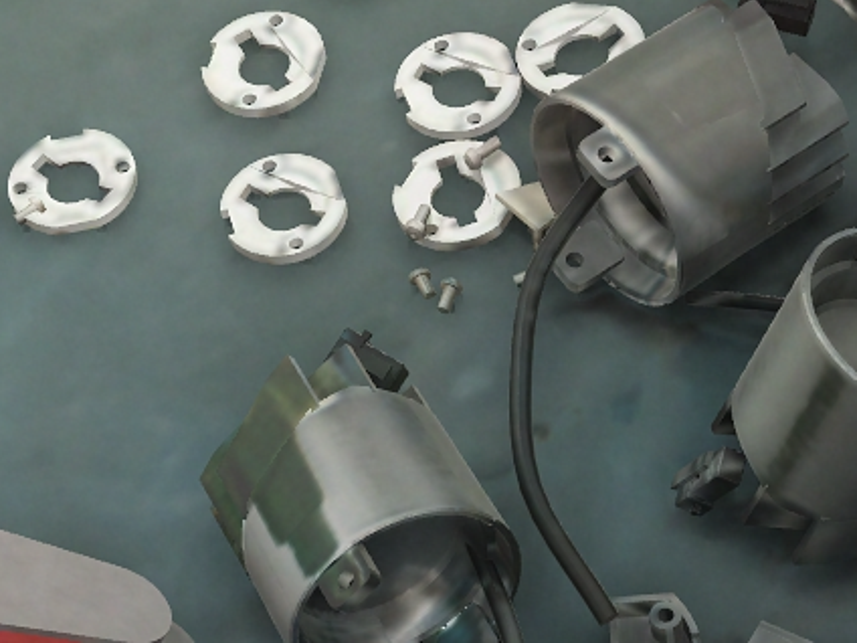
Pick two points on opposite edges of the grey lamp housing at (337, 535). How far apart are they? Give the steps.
True span ≈ 4.3 cm
Edges: (252, 583), (466, 464)
Span in pixels = √((466 − 252)² + (583 − 464)²) = 245 px
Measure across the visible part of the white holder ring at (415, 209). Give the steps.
True span ≈ 2.5 cm
Edges: (394, 211), (521, 180)
Span in pixels = √((521 − 394)² + (211 − 180)²) = 131 px
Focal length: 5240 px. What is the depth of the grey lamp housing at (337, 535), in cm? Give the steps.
Distance = focal length × true span / span in pixels = 5240 × 4.3 / 245 = 92.0 cm
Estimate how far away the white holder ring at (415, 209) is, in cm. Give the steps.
Distance = focal length × true span / span in pixels = 5240 × 2.5 / 131 = 100.0 cm
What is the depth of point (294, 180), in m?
1.02
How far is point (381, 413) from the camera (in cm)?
92.7
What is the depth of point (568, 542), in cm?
92.6
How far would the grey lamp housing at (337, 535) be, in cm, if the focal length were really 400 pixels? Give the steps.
Distance = focal length × true span / span in pixels = 400 × 4.3 / 245 = 7.0 cm
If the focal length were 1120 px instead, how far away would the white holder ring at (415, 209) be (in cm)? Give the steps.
Distance = focal length × true span / span in pixels = 1120 × 2.5 / 131 = 21.4 cm
